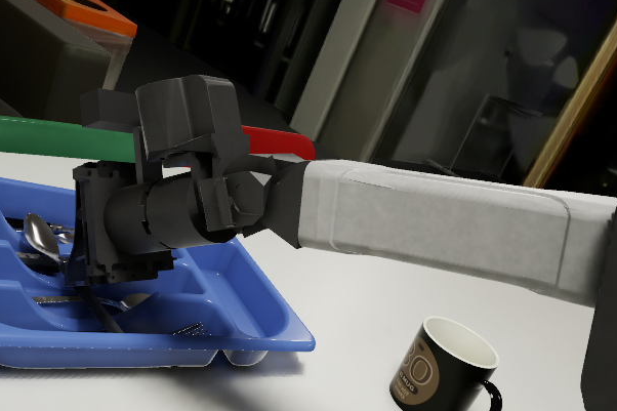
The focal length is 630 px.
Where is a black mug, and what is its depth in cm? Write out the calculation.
Pixel: (438, 348)
Edges: (405, 354), (502, 406)
Span in the image = sqrt((502 - 405)^2 + (406 - 354)^2) = 110 px
Real span: about 11.4 cm
Distance = focal length * real span / span in the image = 630 * 11.4 / 110 = 65.3 cm
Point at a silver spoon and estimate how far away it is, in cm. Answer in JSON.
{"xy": [36, 234], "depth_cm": 63.2}
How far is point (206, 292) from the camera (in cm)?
63.8
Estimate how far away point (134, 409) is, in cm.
51.8
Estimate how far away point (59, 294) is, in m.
0.61
